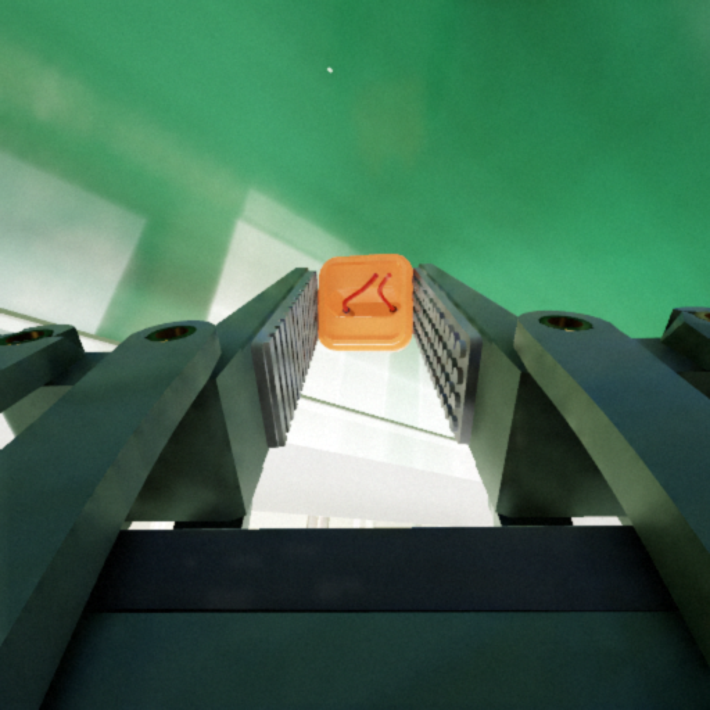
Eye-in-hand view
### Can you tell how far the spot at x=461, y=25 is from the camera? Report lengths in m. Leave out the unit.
0.092

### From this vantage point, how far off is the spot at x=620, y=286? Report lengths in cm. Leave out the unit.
18.1

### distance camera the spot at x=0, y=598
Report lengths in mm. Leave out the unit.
15

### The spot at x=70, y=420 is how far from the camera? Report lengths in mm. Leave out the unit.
27

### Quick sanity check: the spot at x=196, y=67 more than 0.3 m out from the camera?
no

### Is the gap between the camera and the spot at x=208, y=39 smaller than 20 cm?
yes

